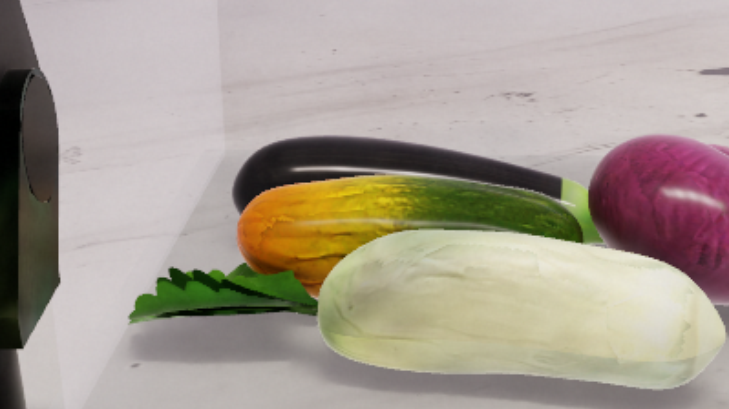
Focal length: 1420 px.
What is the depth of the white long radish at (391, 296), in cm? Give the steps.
Actual span ≈ 19.6 cm
Opposite edges: (157, 279), (721, 321)
Span in pixels = √((721 - 157)² + (321 - 279)²) = 566 px
Distance = focal length × actual span / span in pixels = 1420 × 19.6 / 566 = 49.2 cm
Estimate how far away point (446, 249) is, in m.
0.46
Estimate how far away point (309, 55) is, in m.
0.85
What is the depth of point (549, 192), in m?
0.56
